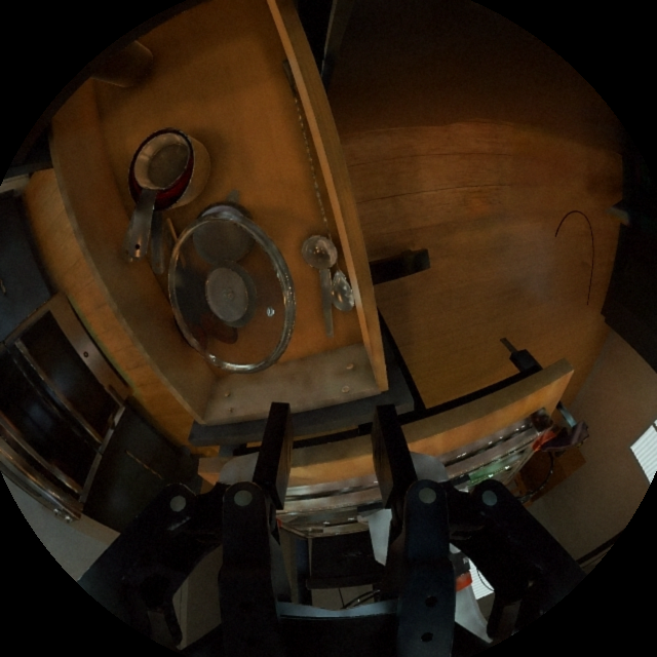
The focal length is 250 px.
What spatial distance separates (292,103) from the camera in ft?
0.577

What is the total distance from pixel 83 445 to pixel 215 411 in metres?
1.155

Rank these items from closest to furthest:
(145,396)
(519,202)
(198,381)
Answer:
(198,381) < (519,202) < (145,396)

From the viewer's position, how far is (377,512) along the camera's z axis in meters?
0.289

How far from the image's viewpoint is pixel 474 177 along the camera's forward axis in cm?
72.1

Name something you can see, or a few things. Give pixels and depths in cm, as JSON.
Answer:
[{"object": "oven door", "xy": [76, 370], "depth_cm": 75.7}, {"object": "glass pot lid", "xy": [206, 275], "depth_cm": 24.1}, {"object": "measuring spoons", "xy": [325, 254], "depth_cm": 27.2}, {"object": "measuring cups", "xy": [153, 168], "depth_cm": 17.0}]

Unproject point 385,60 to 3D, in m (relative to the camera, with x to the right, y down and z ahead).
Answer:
(0.057, -0.267, 0.134)

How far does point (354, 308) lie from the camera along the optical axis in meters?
0.320

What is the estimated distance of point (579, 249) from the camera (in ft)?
2.909

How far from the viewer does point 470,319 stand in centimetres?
109.9

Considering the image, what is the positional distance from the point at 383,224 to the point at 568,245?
3.863 ft

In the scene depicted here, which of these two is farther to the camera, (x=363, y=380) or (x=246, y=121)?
(x=363, y=380)

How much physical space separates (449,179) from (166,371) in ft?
3.327

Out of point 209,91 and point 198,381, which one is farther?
point 198,381

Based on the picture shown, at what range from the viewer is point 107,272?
0.180 m

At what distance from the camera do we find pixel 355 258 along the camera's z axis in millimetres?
192

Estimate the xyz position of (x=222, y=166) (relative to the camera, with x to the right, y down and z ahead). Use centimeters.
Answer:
(-11.3, -17.3, 20.7)

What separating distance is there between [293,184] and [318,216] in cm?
4.6
